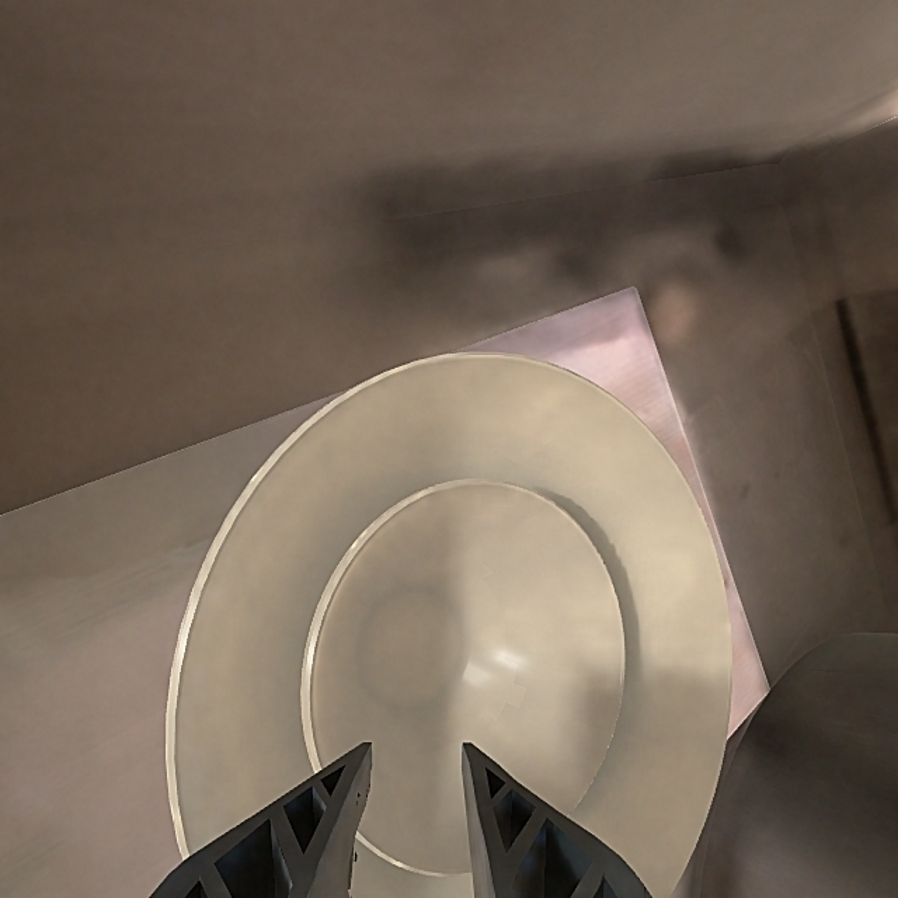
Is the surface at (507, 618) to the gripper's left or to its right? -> Right
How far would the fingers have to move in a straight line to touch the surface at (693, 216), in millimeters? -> Approximately 306 mm
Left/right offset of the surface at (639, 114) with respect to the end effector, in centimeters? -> Right: 7.1 cm
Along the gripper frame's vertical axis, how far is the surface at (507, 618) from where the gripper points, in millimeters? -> Down: 28 mm
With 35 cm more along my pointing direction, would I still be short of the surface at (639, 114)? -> Nope
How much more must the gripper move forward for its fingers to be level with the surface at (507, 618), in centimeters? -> Approximately 11.0 cm
